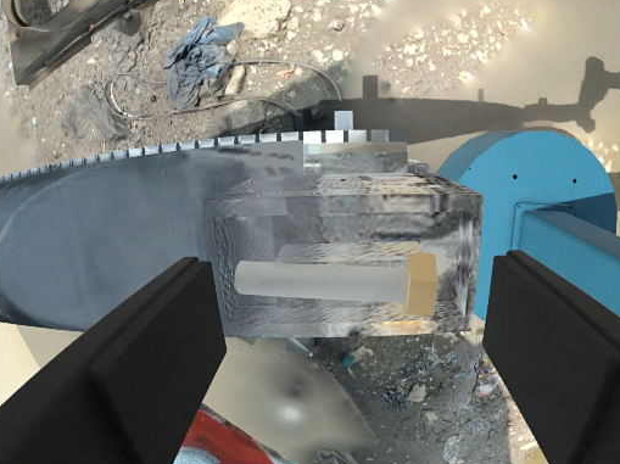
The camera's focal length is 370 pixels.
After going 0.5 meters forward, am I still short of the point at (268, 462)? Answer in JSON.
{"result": false}
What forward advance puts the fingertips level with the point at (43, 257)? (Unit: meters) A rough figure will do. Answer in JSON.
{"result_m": 0.02}
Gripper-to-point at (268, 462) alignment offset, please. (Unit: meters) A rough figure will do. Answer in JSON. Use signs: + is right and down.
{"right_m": -0.11, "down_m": 0.36}
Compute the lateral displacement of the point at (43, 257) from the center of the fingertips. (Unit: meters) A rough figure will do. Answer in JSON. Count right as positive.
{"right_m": -0.10}
